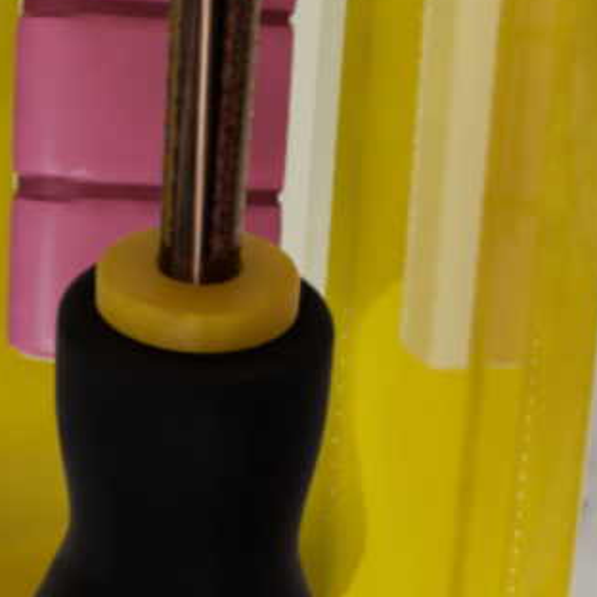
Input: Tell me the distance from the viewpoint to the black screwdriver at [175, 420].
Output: 6.7 centimetres
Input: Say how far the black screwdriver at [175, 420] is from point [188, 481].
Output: 0.4 centimetres
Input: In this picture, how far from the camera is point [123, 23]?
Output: 17.6 centimetres
